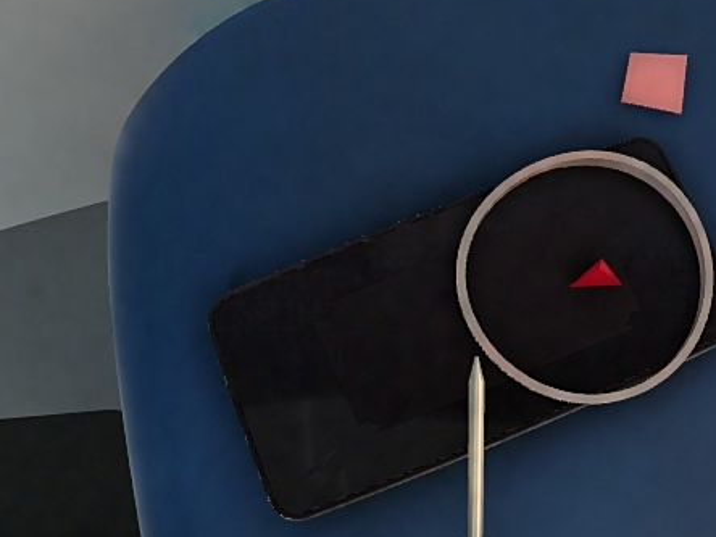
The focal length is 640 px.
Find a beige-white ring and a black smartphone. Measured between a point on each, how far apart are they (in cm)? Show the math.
Beige-white ring: pixel (645, 173), depth: about 20.1 cm
Black smartphone: pixel (387, 350), depth: about 19.7 cm
Difference across the image: about 10.2 cm
Depth difference = 20.1 - 19.7 = 0.4 cm
Distance = sqrt(difference across the image^2 + depth difference^2) = sqrt(10.2^2 + 0.4^2) = 10.2 cm
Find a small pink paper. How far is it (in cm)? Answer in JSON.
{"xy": [657, 79], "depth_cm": 21.9}
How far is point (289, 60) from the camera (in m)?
0.23
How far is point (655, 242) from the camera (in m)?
0.20
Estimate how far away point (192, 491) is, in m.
0.21
